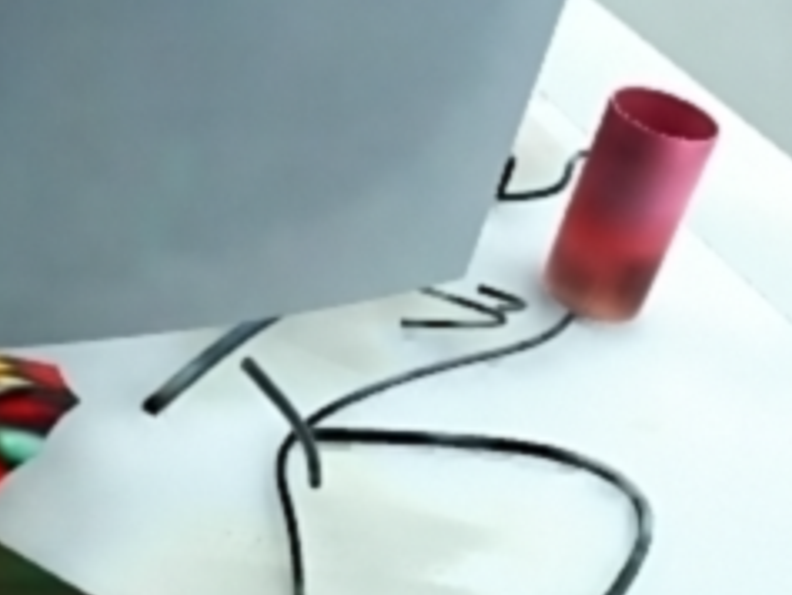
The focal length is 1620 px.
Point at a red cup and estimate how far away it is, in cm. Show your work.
Position in the image: (609, 275)
Edges: (577, 314), (674, 94)
Size in pixels = √((674 - 577)² + (314 - 94)²) = 240 px
True size ≈ 13.2 cm
Depth = focal length · true size / size in pixels = 1620 · 13.2 / 240 = 89.1 cm
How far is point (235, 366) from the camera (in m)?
0.800
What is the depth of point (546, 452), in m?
0.799
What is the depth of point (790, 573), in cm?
78.0
